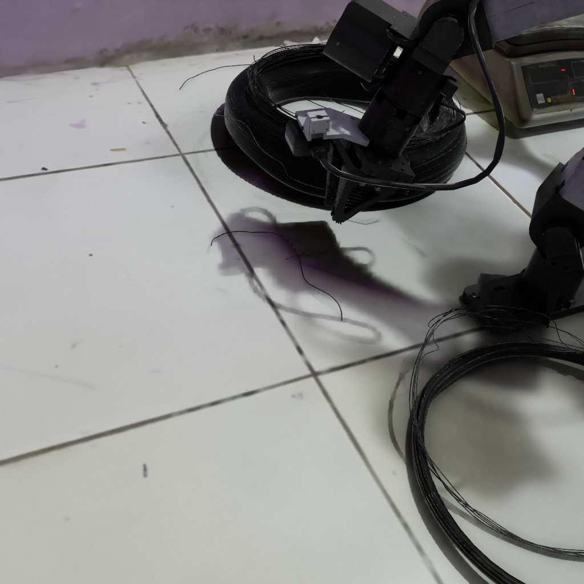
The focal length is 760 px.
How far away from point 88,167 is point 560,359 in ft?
2.019

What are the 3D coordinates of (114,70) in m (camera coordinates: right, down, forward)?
(-0.272, -0.339, 1.167)

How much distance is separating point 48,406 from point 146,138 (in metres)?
0.464

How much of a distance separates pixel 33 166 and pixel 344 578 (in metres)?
0.638

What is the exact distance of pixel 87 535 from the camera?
616mm

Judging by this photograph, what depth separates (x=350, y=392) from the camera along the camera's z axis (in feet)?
2.503

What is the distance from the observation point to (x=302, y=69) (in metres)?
1.151

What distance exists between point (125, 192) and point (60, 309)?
0.704 feet

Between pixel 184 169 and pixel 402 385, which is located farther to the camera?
pixel 184 169

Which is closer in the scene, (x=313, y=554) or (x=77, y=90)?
(x=313, y=554)

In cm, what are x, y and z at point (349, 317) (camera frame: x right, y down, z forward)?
(6.3, 2.9, 84.0)

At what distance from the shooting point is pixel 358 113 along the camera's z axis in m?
1.169

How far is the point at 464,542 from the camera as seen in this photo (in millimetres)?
633

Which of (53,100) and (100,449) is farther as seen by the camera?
(53,100)

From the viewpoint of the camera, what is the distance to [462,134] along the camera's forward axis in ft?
3.464

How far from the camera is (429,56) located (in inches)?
28.84

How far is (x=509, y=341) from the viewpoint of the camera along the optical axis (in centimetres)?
84.6
